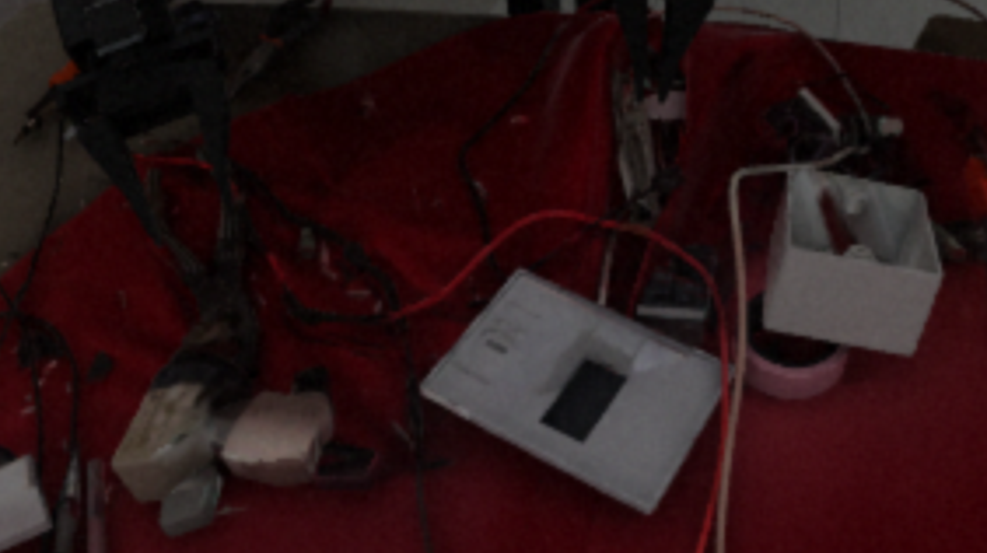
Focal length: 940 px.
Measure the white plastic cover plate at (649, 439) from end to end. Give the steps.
Physical size: about 12.5 cm
Edge pixels: (471, 325), (692, 442)
Size in pixels = sqrt((692 - 471)^2 + (442 - 325)^2) = 250 px
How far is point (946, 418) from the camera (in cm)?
43.9
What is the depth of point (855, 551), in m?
0.391
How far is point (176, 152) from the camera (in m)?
0.641
